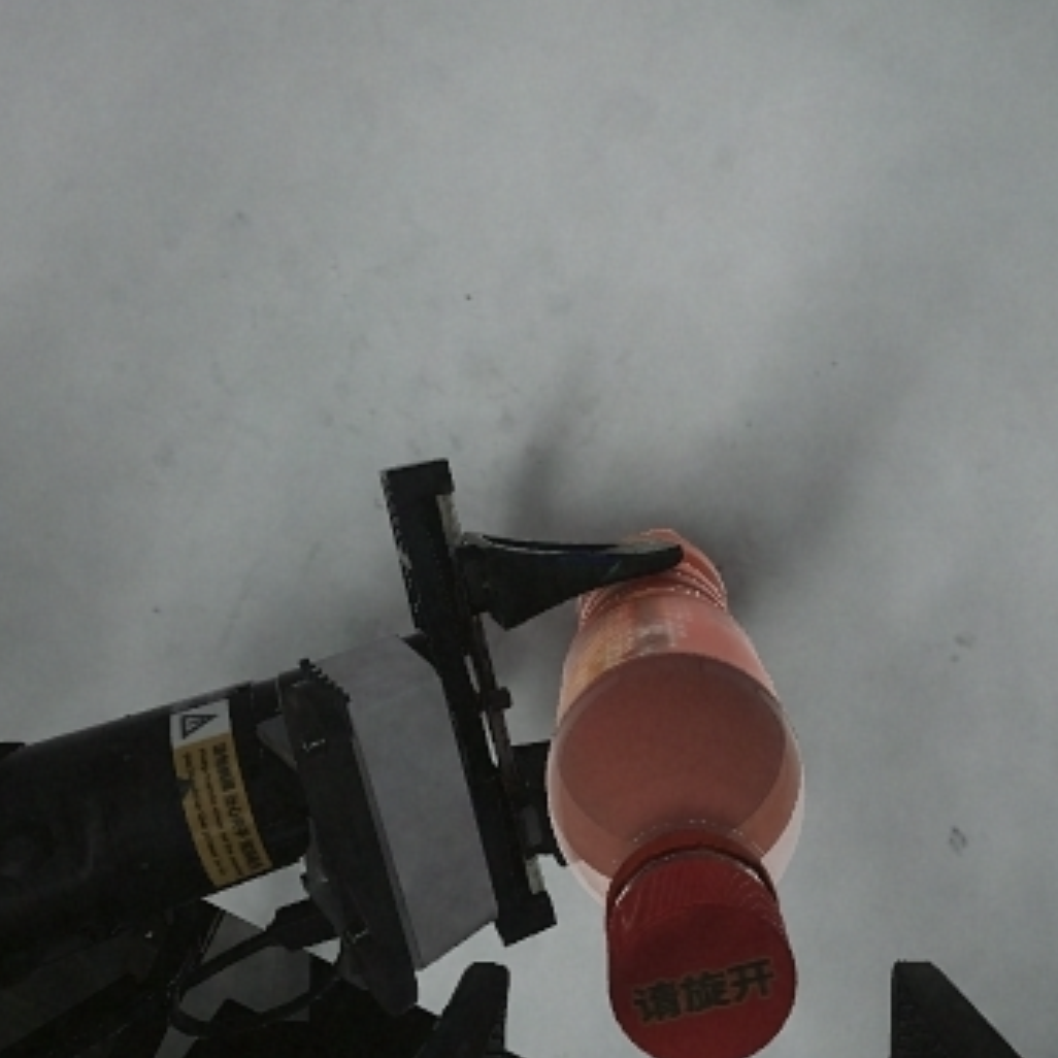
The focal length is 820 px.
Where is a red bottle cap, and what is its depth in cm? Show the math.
Pixel: (734, 985)
Edge pixels: (606, 965), (795, 965)
Span in pixels = 795 - 606 = 189 px
Real span ≈ 2.9 cm
Distance = focal length * real span / span in pixels = 820 * 2.9 / 189 = 12.6 cm
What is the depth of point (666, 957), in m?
0.126
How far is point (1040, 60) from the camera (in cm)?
40.1
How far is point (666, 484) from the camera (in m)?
0.383
